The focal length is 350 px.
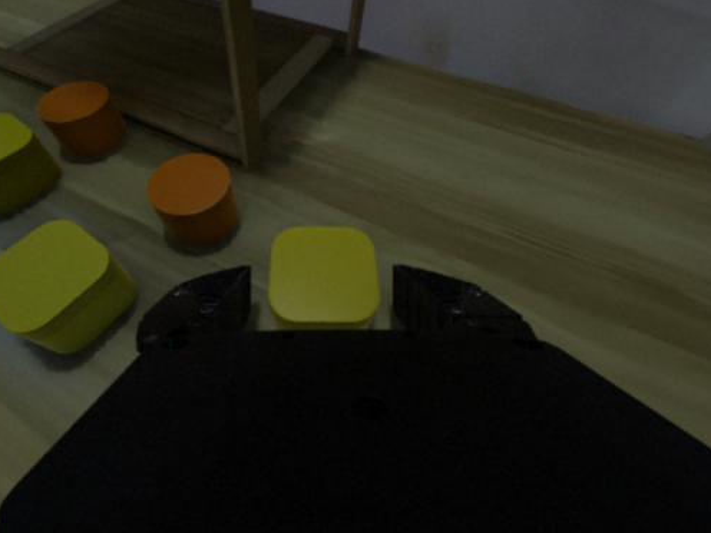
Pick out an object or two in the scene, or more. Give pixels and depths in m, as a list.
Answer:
- yellow square container (70, 338): 0.163 m

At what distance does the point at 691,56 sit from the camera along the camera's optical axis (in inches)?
11.83

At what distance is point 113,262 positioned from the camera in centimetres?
16.8

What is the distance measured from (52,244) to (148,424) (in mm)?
184

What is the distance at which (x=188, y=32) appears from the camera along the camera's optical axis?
317mm

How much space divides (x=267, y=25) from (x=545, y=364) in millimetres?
415

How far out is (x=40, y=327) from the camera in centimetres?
14.3

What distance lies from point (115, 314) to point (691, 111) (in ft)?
1.539

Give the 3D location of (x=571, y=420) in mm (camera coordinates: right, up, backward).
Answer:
(27, -19, -54)

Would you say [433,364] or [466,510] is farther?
[433,364]

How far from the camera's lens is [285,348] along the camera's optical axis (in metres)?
0.067

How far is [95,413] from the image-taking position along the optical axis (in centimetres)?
4.5

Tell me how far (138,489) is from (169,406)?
1.3 cm

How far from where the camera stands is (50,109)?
20.8cm

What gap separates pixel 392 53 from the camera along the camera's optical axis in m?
0.378

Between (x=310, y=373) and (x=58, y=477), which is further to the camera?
(x=310, y=373)

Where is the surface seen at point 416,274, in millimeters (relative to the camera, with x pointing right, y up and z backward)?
(25, -1, -176)
